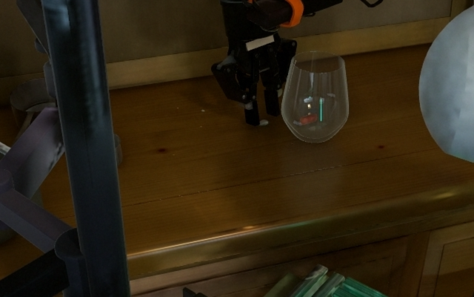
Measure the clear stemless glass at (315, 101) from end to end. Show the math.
Real span: about 12.3 cm
Edges: (315, 50), (315, 142)
Apparent span = 142 - 50 = 92 px
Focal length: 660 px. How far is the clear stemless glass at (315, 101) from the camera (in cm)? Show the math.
Distance = focal length * real span / apparent span = 660 * 12.3 / 92 = 88.2 cm
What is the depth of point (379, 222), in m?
0.800
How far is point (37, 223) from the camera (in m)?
0.522
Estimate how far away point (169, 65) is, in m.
1.041
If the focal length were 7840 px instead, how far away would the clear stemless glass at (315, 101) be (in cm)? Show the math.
Distance = focal length * real span / apparent span = 7840 * 12.3 / 92 = 1048.2 cm
